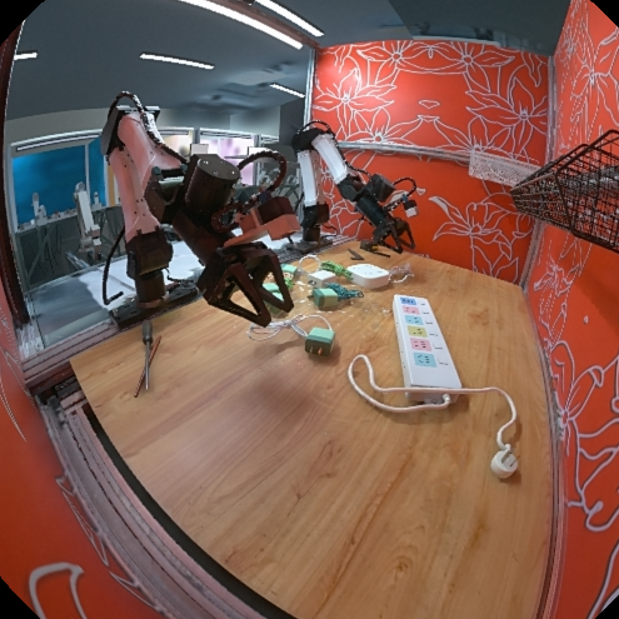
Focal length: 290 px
Relative to the camera, the white power socket located at x=368, y=278 sits at a depth of 0.69 metres.
The distance from the camera to the green plug located at x=325, y=343 is 0.43 metres.
From where the picture was taken, the black wire basket located at x=564, y=204 is about 0.18 metres away.
Of the spot at x=365, y=554 and the white power strip located at x=419, y=365, the one farther from the camera is the white power strip located at x=419, y=365.
In the comparison between the spot at x=318, y=558 and the spot at x=360, y=236, the closer to the camera is the spot at x=318, y=558.
Judging by eye, the spot at x=499, y=229 is 0.87 metres from the camera.
